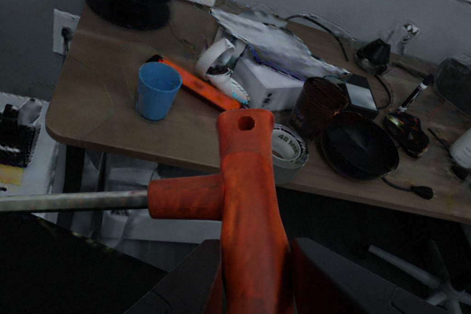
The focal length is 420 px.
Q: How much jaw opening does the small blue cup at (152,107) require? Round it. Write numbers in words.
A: seven centimetres
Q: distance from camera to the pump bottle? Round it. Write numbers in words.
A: ninety-nine centimetres
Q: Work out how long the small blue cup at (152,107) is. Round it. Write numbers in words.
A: eleven centimetres
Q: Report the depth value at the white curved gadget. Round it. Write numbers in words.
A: eighty-six centimetres
